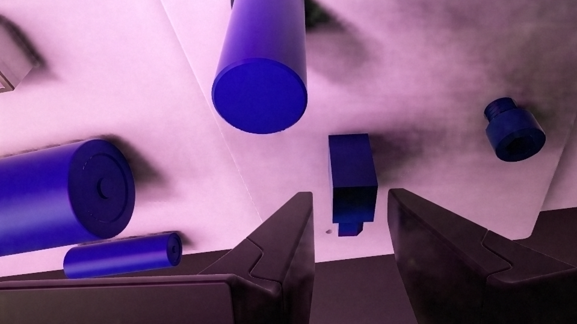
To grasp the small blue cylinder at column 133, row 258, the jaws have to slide left.
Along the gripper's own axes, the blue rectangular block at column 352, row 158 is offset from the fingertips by 0.1 centimetres right, 1.3 centimetres up and 0.6 centimetres forward.
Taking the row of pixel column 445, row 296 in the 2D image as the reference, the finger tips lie above it.
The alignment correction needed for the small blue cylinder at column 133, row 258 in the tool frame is 8.7 centimetres left and 4.9 centimetres down.
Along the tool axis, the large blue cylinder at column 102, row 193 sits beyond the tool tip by 1.7 centimetres.
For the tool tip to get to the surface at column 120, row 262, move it 9.3 centimetres left, 5.1 centimetres down and 4.6 centimetres forward.
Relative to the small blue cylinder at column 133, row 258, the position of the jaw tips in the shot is higher.
